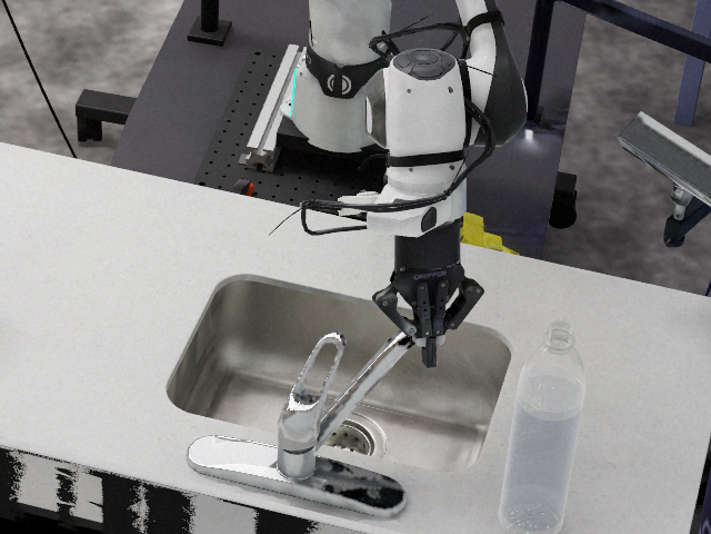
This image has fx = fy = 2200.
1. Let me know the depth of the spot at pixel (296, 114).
Somewhere near 10.3 feet.
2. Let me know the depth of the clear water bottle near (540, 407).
Somewhere near 7.6 feet.
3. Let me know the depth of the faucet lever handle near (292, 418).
Somewhere near 8.0 feet.
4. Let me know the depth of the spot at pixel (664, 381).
Somewhere near 8.8 feet.
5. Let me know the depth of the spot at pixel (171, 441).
Somewhere near 8.3 feet.
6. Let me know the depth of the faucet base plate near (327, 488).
Somewhere near 8.1 feet.
